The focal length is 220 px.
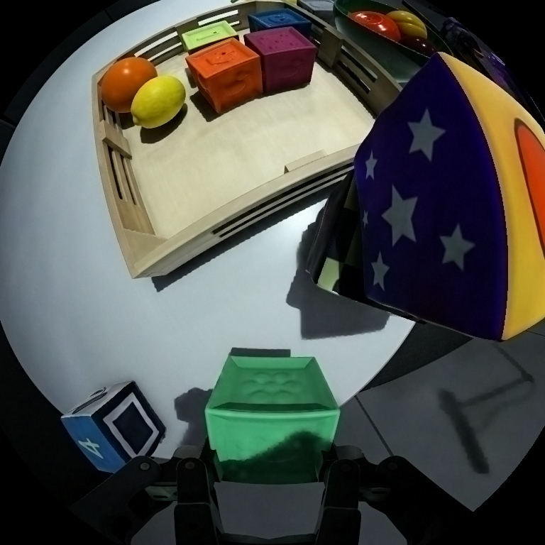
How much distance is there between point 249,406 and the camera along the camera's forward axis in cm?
7.8

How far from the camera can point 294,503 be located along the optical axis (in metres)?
0.39

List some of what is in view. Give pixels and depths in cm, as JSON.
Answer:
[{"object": "number cube", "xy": [102, 424], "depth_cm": 11.5}, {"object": "orange cube", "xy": [236, 67], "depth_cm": 12.7}, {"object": "colourful picture cube", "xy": [480, 208], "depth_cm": 2.9}, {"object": "yellow lemon", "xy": [150, 102], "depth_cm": 12.9}, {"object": "green cube", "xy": [268, 439], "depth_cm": 7.1}]

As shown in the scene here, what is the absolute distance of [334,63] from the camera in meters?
0.16

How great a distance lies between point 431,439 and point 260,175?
944mm

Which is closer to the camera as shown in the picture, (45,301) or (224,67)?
(224,67)

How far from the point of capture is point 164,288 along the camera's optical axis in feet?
0.61

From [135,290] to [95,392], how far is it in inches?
5.92

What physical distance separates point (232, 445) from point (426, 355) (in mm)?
1284

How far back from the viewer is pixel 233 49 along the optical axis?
4.80 inches

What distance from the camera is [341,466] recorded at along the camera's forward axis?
0.182 ft

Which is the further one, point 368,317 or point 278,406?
point 368,317

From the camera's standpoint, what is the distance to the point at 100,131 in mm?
125

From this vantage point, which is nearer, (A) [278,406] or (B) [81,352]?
(A) [278,406]

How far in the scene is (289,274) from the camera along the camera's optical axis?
0.606ft

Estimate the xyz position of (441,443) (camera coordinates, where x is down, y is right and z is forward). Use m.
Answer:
(0.600, 0.592, 0.410)

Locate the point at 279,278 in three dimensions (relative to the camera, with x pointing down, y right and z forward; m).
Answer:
(0.005, 0.006, 0.185)

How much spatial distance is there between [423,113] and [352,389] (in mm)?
226
